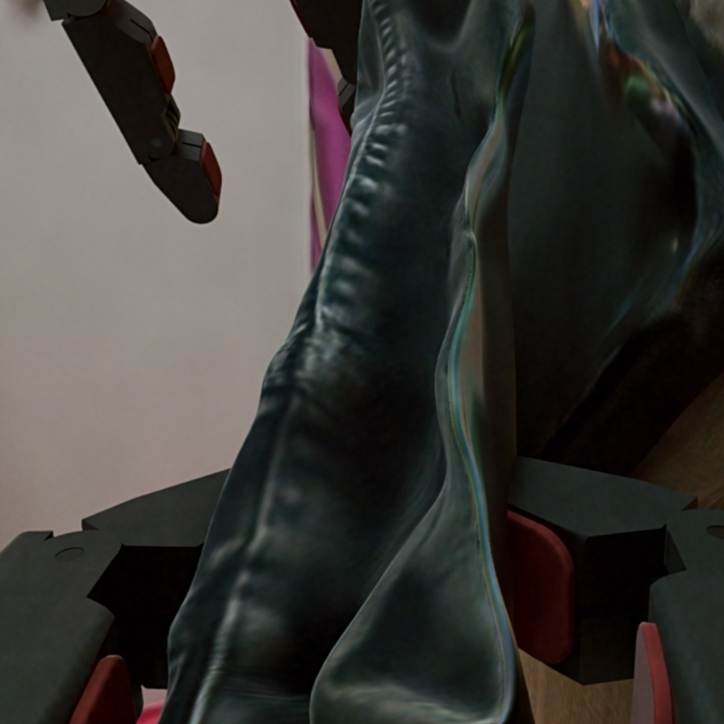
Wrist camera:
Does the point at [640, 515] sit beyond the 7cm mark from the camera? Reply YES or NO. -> YES
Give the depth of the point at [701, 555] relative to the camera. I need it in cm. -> 13.4
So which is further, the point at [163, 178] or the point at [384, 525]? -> point at [163, 178]
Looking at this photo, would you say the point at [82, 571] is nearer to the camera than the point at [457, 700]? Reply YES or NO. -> NO
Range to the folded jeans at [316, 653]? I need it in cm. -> 13.8
